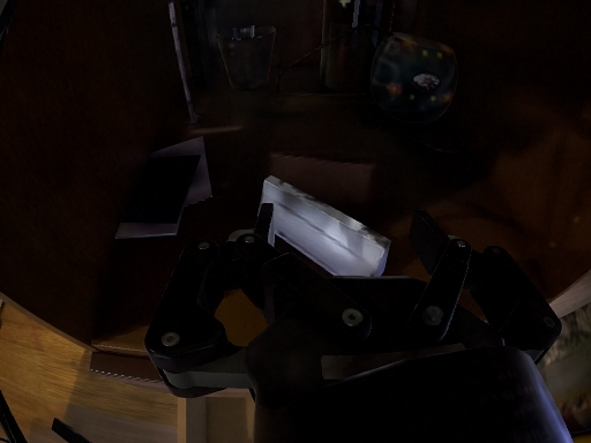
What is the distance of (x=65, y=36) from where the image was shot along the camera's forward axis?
0.103 metres

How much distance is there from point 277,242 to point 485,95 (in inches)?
9.86

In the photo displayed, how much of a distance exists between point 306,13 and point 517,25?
27.3 centimetres

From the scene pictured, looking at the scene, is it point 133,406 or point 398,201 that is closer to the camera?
point 398,201

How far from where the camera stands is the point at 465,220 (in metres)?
0.202

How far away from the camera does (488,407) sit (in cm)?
2.8

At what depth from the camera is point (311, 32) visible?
1.123 ft

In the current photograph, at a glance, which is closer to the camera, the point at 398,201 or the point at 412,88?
the point at 398,201

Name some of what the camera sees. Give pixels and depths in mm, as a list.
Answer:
- rounded container (409,66): 230 mm
- drinking glass (242,43): 268 mm
- whitish rectangular block (328,235): 161 mm
- thin white stick (174,28): 200 mm

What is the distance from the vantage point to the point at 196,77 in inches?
13.04

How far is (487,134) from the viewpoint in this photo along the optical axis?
229mm

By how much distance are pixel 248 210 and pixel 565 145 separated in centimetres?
24.9

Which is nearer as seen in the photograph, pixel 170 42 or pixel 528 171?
pixel 528 171

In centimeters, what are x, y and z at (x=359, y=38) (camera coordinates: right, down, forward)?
(7.2, -20.6, 26.6)

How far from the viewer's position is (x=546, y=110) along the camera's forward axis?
14.8 cm

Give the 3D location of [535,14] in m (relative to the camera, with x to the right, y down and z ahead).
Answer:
(0.195, -0.169, 0.124)

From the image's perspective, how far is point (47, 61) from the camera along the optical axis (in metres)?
0.095

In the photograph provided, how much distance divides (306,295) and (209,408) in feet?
1.109
